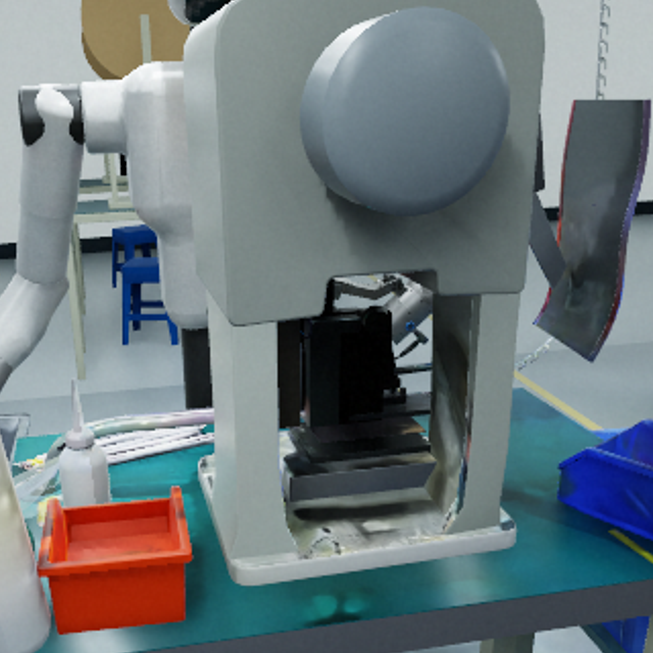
Is the crimping press at (296, 109) farther from the camera than the blue bin at (649, 498), or is it the other way around? Reply in plain English.
Answer: The blue bin sits farther back.
Give me the depth of the white plastic squeeze bottle at (86, 456). Reply in plain English.
Answer: About 85.0 cm.
Is the gap between the camera and the red parts tray at (90, 570) smaller than 48 cm? Reply YES or NO.
Answer: NO
Compute the norm of the vector from the red parts tray at (90, 570) to the white plastic squeeze bottle at (86, 456). Reply in plain English.
Answer: ~22.2 cm
